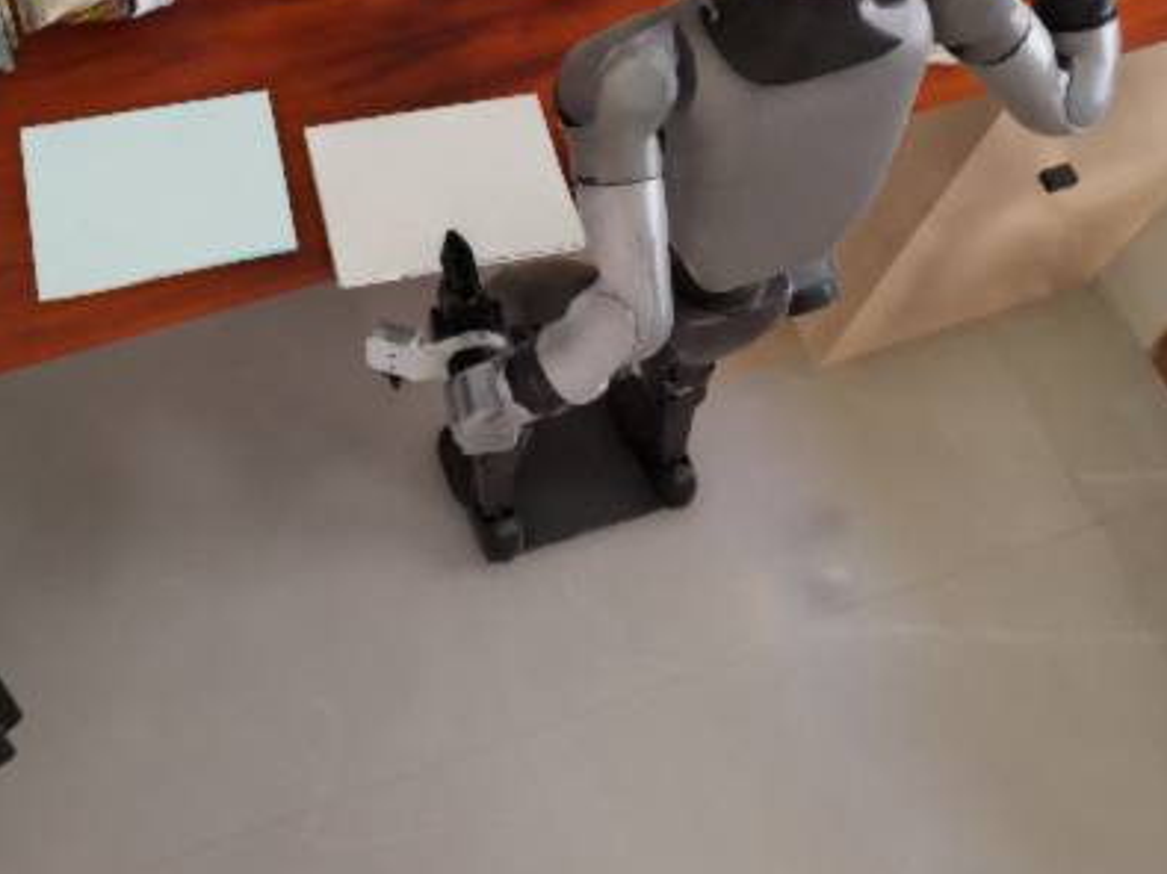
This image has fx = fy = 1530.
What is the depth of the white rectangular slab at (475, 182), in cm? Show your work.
Physical size ~ 23.0 cm
Opposite edges: (322, 208), (561, 169)
Apparent size = sqrt((561 - 322)**2 + (208 - 169)**2) = 242 px
Depth = focal length * physical size / apparent size = 1530 * 23.0 / 242 = 145.4 cm
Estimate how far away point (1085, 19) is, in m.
1.252
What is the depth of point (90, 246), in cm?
139.5
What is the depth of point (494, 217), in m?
1.419
